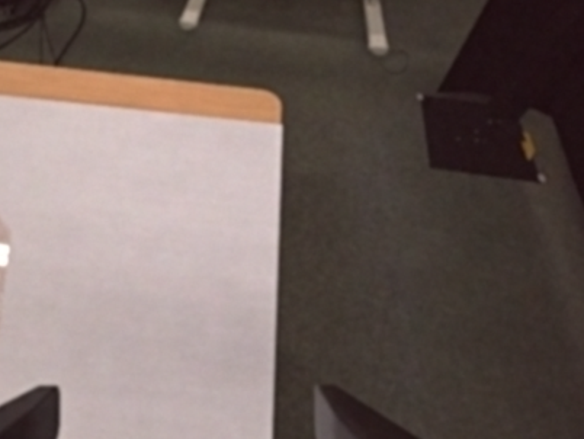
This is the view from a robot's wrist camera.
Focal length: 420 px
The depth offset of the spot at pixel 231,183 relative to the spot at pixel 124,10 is -1.141 metres.
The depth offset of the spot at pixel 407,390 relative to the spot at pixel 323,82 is -0.462 metres.
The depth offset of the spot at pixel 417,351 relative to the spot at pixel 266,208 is 0.695 metres.
